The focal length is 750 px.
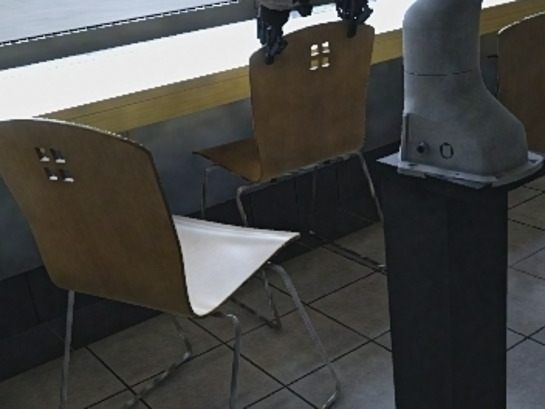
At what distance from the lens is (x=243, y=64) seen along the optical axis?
7.003 ft

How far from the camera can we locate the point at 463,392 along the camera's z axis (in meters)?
1.23

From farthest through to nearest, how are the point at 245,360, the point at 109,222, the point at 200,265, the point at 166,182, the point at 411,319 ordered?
the point at 166,182, the point at 245,360, the point at 200,265, the point at 109,222, the point at 411,319

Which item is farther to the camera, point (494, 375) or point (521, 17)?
point (521, 17)

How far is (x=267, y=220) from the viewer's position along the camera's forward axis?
9.272ft

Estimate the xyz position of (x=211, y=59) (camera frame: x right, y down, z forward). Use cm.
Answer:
(-18.0, -42.8, 225.7)

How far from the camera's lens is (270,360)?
6.723 ft

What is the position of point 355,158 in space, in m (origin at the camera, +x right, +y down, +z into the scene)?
(0.333, -0.183, 3.011)

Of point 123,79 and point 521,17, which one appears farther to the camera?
point 521,17

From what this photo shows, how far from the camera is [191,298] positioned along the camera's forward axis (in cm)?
151.9

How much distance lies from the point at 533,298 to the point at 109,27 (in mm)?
1664

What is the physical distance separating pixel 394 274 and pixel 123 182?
19.04 inches

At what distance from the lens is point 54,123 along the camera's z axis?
128.0cm

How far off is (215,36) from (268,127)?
75.8cm

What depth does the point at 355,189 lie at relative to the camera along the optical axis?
305.1 cm

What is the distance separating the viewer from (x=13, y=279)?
7.603ft

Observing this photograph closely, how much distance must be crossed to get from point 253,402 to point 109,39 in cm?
141.0
